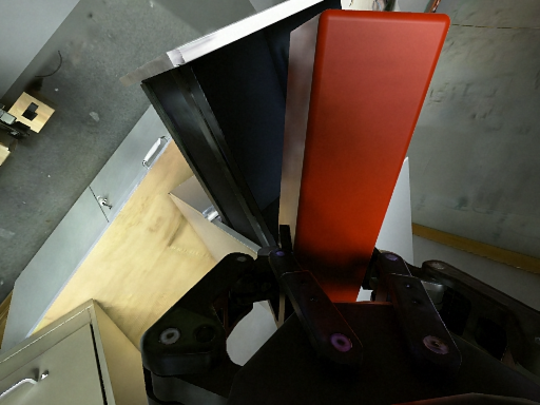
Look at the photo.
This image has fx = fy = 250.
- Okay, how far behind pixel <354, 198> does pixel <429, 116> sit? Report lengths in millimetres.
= 1302
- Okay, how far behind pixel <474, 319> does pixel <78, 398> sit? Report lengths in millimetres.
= 464
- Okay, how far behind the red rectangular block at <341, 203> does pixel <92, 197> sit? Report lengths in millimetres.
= 1130
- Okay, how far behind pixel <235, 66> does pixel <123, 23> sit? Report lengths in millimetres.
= 837
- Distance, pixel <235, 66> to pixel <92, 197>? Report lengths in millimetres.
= 1058
